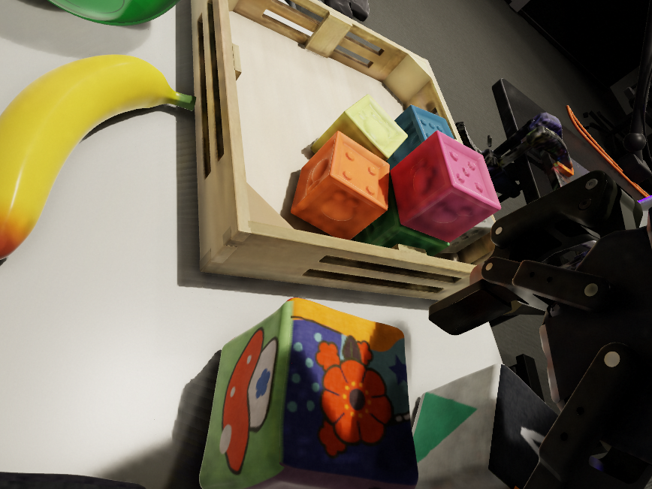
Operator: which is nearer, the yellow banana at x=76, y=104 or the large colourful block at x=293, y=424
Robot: large colourful block
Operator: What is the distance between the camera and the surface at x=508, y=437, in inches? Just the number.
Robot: 10.7
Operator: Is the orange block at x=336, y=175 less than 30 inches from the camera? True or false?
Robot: True.
